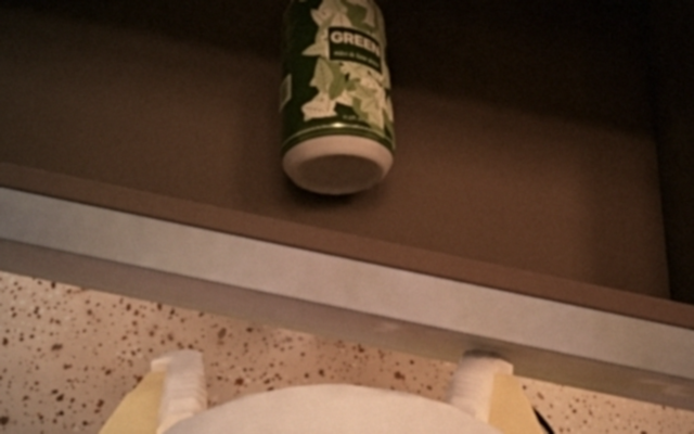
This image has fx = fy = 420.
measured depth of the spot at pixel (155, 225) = 14.9 cm
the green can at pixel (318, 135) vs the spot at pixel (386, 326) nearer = the spot at pixel (386, 326)
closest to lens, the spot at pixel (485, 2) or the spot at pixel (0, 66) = the spot at pixel (0, 66)
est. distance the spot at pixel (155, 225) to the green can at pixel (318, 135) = 9.2 cm
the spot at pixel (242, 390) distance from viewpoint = 81.3 cm
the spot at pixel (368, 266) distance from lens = 15.1 cm
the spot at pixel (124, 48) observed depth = 29.2 cm
